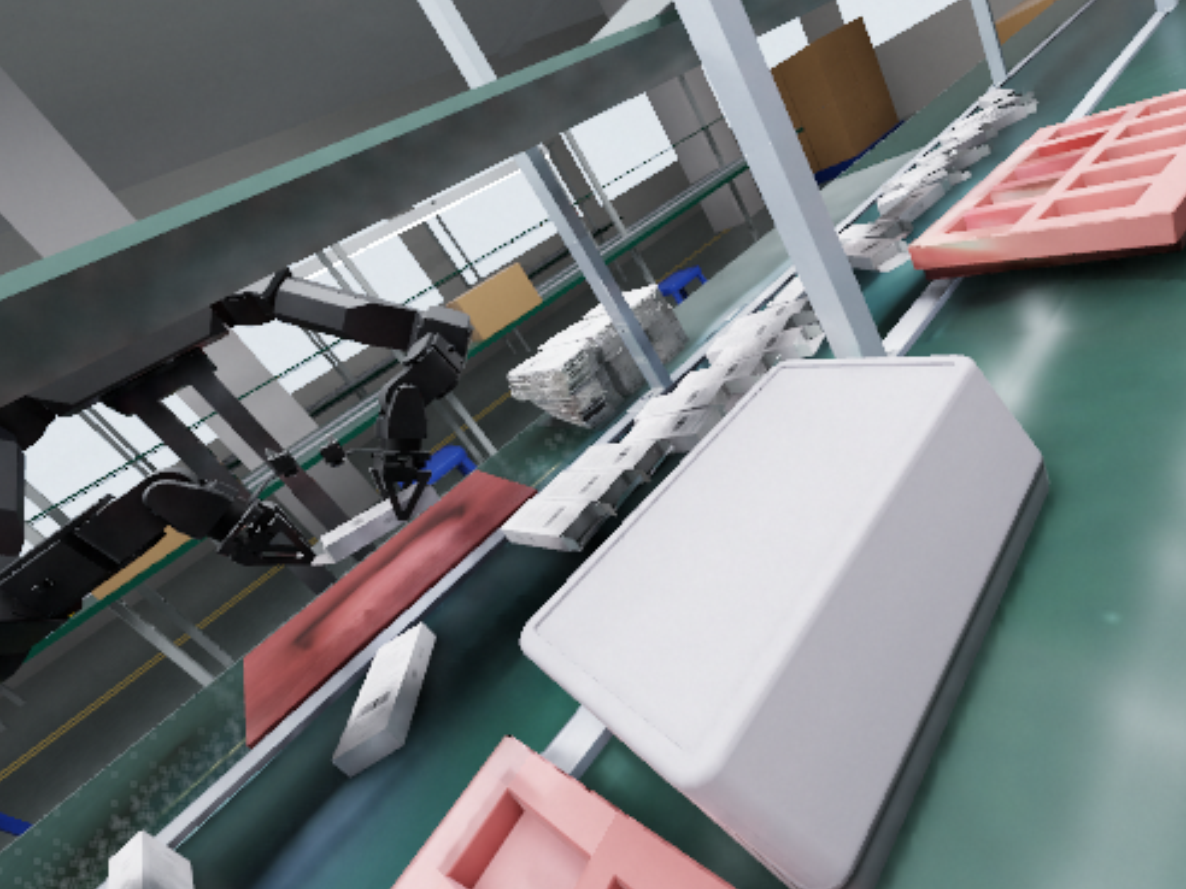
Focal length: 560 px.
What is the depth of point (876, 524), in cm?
34.3
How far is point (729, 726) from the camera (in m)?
0.273
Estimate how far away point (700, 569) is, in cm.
37.9
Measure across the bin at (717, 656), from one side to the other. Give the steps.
Actual span ≈ 25.6 cm
Edge pixels: (689, 455), (959, 695)
Span in pixels = √((959 − 689)² + (695 − 455)²) = 361 px
